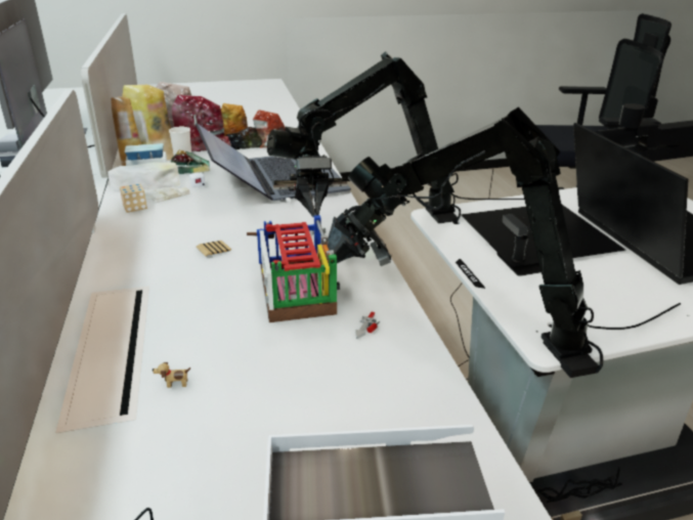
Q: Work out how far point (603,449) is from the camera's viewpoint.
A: About 1.60 m
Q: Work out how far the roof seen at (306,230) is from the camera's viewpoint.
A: About 1.25 m
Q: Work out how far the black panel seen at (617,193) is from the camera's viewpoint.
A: About 1.37 m
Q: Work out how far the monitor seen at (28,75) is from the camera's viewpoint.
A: About 1.85 m
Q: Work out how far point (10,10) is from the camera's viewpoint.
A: About 1.76 m
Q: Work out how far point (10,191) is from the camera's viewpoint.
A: About 0.90 m
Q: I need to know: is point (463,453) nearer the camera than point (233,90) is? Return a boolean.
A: True
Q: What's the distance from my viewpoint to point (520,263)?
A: About 1.35 m
